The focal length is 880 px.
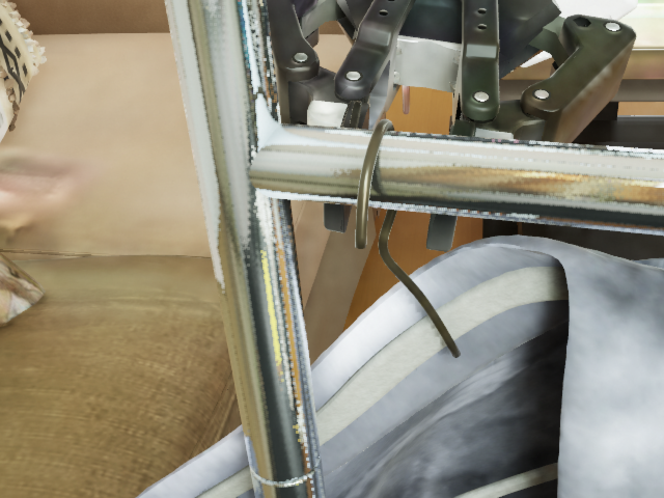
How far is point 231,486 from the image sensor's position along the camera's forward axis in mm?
341

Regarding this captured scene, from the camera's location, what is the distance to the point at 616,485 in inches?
12.48

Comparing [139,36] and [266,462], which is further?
[139,36]

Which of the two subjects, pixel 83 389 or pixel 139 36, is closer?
pixel 83 389

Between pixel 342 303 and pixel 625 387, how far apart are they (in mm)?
1234

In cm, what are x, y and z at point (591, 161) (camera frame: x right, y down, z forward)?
(6.1, -2.1, 20.8)

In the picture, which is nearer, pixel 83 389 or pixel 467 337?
pixel 467 337

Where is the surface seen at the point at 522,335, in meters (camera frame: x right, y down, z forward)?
(0.068, 0.031, 0.315)

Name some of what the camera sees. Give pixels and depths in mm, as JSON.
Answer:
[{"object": "clothes rack", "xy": [263, 271], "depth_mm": 250}]

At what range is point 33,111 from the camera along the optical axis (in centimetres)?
130.3

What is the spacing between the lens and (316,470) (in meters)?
0.303

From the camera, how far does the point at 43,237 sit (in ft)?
3.331

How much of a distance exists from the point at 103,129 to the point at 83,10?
520 mm

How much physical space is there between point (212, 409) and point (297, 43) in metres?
0.518

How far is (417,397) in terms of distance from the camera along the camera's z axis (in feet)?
1.068

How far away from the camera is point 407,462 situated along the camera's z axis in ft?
1.270

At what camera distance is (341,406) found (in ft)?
1.046

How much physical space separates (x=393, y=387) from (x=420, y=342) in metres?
0.026
